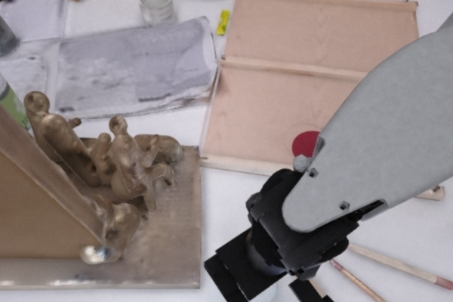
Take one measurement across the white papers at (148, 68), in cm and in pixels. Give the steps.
Real size: about 36.5 cm
Edges: (56, 83), (216, 58)
Size in pixels = sqrt((216 - 56)^2 + (83 - 58)^2) = 162 px
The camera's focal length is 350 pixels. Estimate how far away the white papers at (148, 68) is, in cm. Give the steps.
Distance = focal length * real size / size in pixels = 350 * 36.5 / 162 = 78.9 cm
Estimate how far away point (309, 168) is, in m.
0.236
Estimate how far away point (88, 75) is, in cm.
78.2
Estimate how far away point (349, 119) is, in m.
0.236
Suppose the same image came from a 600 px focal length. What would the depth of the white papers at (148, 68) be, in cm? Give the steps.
Distance = focal length * real size / size in pixels = 600 * 36.5 / 162 = 135.2 cm
